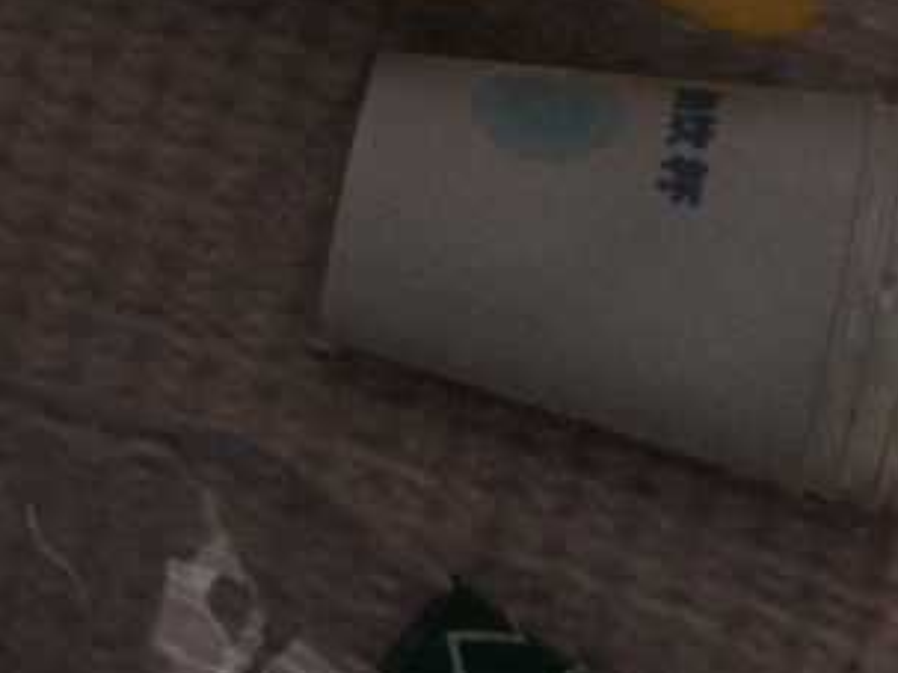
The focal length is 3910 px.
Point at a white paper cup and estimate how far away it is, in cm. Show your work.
Location: (727, 211)
Edge pixels: (340, 194), (853, 297)
Size in pixels = √((853 - 340)² + (297 - 194)²) = 523 px
Actual size ≈ 8.6 cm
Depth = focal length × actual size / size in pixels = 3910 × 8.6 / 523 = 64.3 cm
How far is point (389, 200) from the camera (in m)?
0.644
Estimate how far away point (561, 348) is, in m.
0.647
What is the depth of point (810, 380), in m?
0.642
